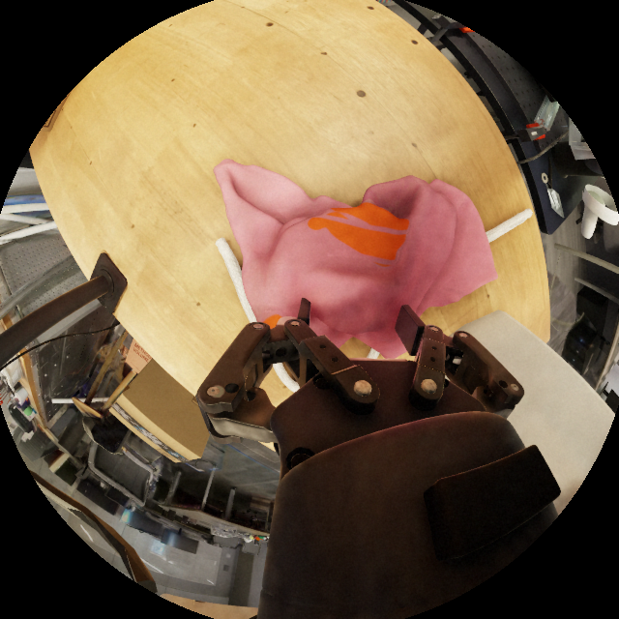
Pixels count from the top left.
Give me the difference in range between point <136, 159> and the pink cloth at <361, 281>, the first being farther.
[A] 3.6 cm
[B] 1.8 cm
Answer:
A
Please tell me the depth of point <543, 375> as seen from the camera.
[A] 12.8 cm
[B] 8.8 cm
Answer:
A
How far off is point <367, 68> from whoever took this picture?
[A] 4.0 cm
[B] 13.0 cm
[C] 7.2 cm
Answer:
B
